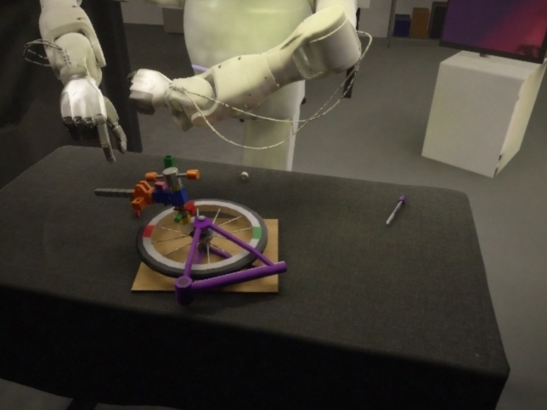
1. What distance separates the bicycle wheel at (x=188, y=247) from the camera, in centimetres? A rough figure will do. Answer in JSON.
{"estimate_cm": 105}
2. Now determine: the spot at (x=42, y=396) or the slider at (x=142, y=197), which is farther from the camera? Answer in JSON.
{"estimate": "spot at (x=42, y=396)"}
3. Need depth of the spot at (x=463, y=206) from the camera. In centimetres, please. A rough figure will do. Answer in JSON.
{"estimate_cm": 121}
